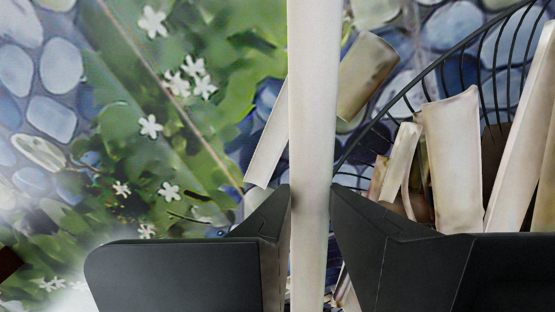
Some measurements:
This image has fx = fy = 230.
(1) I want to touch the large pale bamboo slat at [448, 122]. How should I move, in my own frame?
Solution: right: 9.5 cm, up: 2.5 cm, forward: 4.7 cm
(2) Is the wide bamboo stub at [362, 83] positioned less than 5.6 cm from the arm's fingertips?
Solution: no
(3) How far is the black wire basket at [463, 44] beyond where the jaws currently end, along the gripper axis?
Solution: roughly 3.5 cm
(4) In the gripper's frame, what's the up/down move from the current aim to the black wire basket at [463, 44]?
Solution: up: 6.9 cm
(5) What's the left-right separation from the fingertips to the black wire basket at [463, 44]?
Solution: right: 8.3 cm
